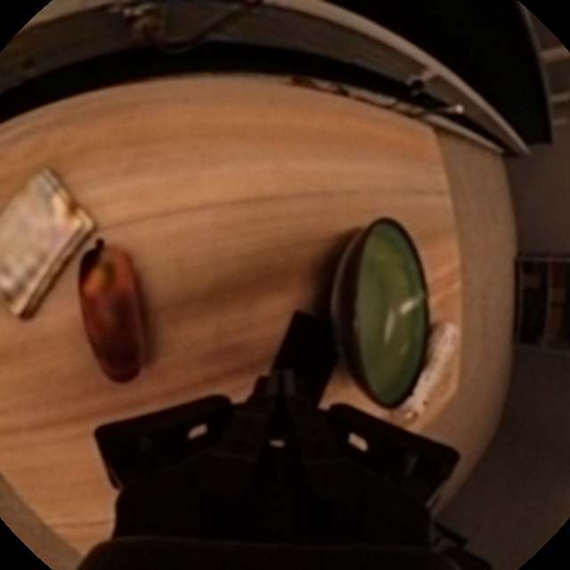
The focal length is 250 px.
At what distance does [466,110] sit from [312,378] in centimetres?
130.0

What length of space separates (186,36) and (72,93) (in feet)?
1.338

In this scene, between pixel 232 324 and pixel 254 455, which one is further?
pixel 232 324

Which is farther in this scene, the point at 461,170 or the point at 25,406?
the point at 461,170

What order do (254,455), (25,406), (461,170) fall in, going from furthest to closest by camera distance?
(461,170) → (25,406) → (254,455)

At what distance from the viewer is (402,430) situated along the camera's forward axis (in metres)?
0.078

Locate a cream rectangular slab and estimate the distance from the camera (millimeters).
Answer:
(53, 215), 130 millimeters

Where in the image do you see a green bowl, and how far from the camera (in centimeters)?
(384, 292), 30.5 centimeters

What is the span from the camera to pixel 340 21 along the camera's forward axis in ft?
0.985

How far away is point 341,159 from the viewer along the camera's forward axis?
0.275 meters

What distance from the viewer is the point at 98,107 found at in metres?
0.148

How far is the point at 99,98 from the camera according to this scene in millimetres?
146

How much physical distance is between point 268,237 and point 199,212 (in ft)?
0.228

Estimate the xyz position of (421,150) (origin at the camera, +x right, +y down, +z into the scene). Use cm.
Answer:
(24.4, -24.1, 36.2)

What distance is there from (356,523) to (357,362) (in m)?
0.140

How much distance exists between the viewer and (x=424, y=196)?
362 millimetres

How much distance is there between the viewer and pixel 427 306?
0.994 feet

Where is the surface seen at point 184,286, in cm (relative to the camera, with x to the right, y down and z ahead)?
(-8.5, 0.1, 20.4)

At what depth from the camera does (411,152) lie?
346 mm
